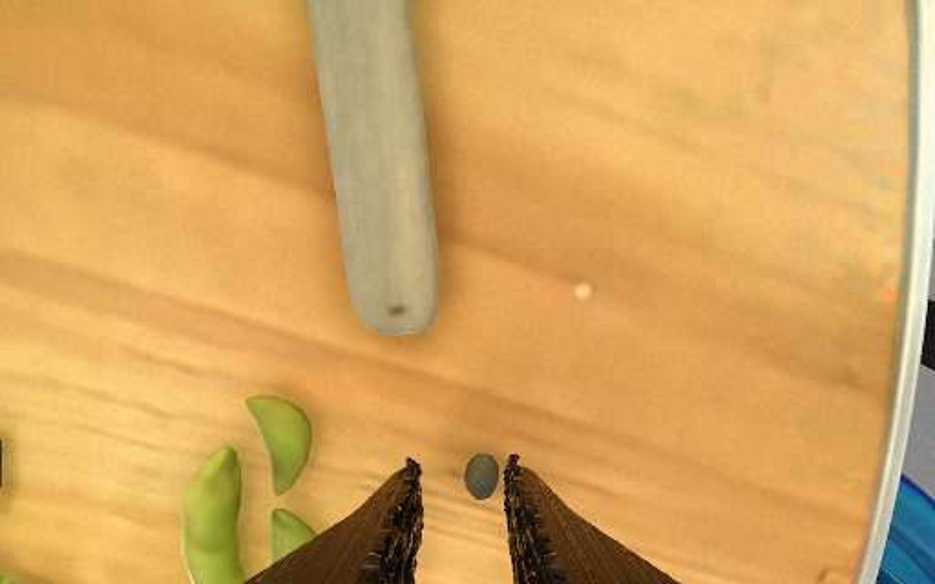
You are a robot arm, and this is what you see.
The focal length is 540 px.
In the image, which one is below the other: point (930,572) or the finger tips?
point (930,572)
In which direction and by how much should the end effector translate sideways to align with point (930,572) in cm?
17.1 right
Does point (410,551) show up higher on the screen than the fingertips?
no
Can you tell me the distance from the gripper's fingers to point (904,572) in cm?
21.9
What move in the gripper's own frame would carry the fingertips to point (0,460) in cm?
11.8 left, 0.2 up, 0.6 forward
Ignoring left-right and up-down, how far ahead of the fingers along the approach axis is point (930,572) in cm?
4.6
